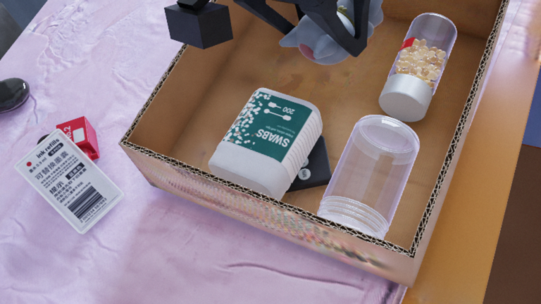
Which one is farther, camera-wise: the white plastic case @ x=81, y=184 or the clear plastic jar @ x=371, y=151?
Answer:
It would be the white plastic case.
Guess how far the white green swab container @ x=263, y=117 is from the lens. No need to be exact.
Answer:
Somewhere near 45 cm.
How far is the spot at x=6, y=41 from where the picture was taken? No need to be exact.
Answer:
Approximately 104 cm.
